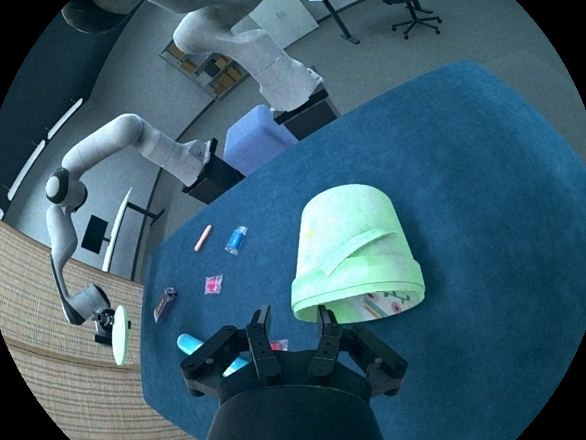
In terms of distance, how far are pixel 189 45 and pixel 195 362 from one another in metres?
0.574

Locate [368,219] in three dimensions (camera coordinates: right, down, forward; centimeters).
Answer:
(7.1, 0.0, 19.4)

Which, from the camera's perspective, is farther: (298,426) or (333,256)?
(333,256)

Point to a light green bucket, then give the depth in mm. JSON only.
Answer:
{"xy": [349, 252], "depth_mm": 168}

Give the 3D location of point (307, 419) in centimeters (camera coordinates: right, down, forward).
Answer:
(0.5, 6.2, 4.7)

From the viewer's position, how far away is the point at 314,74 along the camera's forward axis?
1.798 feet

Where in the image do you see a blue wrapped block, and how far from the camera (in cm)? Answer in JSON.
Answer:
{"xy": [233, 245], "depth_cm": 47.1}

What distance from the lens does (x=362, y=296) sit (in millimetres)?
268

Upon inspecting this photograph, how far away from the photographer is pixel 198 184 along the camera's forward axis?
0.785 metres

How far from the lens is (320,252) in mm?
192

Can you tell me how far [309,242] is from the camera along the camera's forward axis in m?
0.212

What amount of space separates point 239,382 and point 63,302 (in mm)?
775

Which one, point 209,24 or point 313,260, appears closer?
point 313,260

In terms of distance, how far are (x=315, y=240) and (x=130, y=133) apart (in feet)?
2.164

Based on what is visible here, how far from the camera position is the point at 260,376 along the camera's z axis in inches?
3.51

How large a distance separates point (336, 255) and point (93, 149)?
80.7cm

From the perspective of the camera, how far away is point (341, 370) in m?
0.100

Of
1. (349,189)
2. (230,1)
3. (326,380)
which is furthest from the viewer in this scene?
(230,1)

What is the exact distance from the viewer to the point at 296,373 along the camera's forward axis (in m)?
0.099
